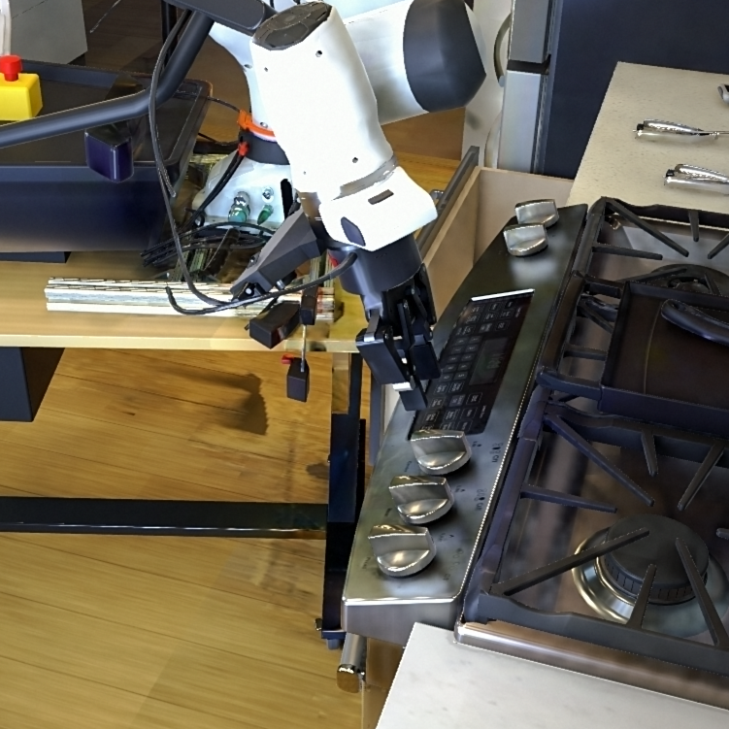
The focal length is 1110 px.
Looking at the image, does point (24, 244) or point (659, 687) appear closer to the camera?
point (659, 687)

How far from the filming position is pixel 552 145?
2.180 m

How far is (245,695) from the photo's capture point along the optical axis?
195.7 cm

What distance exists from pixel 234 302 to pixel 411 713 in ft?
1.143

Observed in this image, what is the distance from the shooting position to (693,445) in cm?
105.1

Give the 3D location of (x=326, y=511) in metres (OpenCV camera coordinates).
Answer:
(-0.075, 0.292, 2.202)

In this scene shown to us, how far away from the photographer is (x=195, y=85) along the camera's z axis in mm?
1866

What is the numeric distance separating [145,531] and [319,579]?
0.356m

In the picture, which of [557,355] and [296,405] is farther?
[296,405]

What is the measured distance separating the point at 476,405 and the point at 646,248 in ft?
1.528

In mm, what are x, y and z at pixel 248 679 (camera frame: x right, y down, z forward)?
(-207, 567, 1985)

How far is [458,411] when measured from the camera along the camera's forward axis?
45.24 inches

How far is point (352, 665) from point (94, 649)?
3.680 ft

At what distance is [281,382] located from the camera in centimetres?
273.8

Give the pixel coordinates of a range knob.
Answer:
(434, 444)

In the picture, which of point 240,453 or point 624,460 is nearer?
point 624,460

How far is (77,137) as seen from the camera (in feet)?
5.662

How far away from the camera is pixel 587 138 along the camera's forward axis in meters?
2.150
